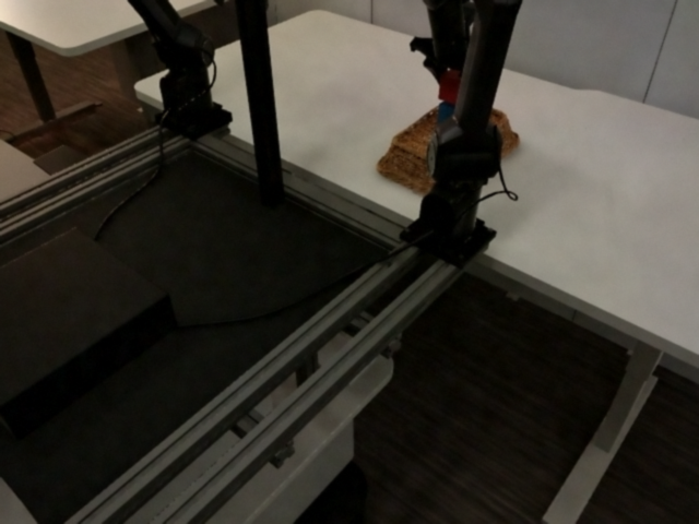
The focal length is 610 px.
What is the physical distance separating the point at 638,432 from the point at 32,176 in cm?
180.5

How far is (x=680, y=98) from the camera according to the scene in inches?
53.83

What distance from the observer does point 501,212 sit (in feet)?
3.66

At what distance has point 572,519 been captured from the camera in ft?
4.66

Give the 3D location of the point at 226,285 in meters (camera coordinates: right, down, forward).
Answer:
(-0.187, 0.036, 0.933)

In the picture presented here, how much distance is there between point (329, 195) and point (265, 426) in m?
0.47

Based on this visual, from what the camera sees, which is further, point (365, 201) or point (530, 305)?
point (530, 305)

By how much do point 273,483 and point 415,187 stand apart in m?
0.58

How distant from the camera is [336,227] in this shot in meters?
1.04

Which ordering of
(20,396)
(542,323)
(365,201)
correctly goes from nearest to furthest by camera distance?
(20,396), (365,201), (542,323)

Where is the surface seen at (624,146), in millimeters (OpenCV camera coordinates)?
(574, -241, 1281)

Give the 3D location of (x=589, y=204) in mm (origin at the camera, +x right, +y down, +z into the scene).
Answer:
(442, -106, 1130)

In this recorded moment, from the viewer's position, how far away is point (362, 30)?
1783 mm

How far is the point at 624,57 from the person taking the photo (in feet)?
4.59

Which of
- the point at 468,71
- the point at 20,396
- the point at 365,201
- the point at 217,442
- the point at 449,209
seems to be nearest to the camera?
the point at 20,396

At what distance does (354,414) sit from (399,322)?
0.35 metres

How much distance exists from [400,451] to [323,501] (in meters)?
0.36

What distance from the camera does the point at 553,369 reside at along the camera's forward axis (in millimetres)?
1786

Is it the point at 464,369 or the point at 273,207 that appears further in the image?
the point at 464,369

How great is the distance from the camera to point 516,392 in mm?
1727

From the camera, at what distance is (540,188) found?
117.1 cm

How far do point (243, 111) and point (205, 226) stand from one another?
1.545 ft

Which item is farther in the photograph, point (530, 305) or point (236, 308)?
point (530, 305)
